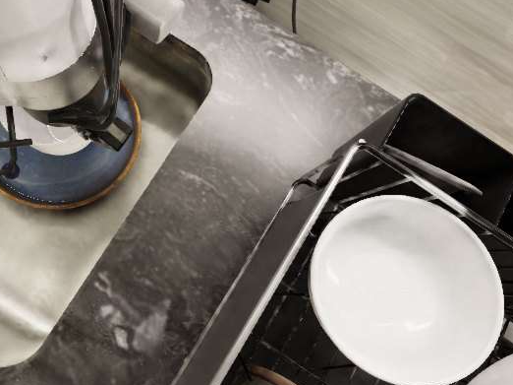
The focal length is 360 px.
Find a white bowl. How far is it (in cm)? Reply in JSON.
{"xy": [399, 315], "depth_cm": 25.8}
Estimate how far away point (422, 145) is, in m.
0.287
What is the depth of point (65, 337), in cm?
34.4
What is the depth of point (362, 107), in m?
0.419
